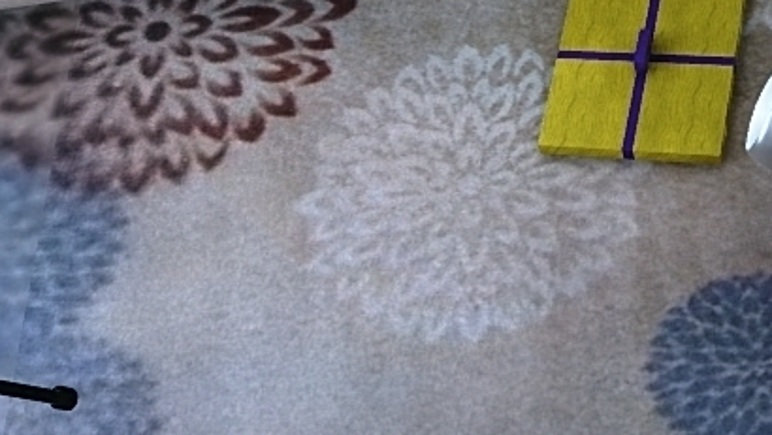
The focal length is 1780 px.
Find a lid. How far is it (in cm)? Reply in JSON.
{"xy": [650, 32], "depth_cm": 236.4}
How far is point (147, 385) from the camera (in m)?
2.26
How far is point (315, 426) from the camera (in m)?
2.16
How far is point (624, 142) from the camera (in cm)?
228.6
